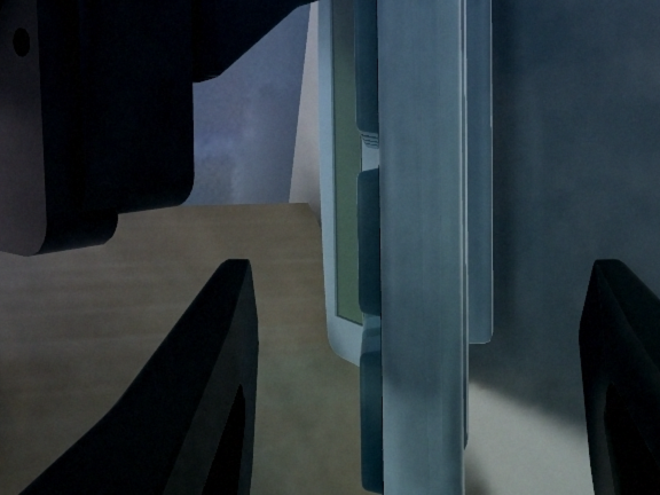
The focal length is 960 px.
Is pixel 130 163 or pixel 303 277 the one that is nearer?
pixel 130 163

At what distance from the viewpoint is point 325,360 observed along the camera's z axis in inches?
10.37

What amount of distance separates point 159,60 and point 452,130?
0.07 metres

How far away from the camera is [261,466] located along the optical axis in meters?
0.23

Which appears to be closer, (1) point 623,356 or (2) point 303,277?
(1) point 623,356

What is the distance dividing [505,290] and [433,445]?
3.65 inches

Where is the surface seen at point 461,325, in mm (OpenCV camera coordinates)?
(15, 9, 106)

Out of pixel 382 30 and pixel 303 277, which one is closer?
pixel 382 30

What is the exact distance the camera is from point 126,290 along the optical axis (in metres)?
0.28

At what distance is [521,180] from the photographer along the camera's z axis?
18.6 cm

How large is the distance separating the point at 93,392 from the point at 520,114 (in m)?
0.13

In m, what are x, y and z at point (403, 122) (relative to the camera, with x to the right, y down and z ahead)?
(0.008, -0.014, 0.104)

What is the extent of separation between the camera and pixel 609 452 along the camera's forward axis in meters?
0.11

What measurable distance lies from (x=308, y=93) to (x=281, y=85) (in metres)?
0.04

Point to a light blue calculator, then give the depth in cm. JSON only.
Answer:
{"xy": [375, 61], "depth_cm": 11.1}

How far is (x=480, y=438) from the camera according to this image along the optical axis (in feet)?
0.69

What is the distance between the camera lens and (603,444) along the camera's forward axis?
109mm

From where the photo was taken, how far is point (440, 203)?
10.4 cm
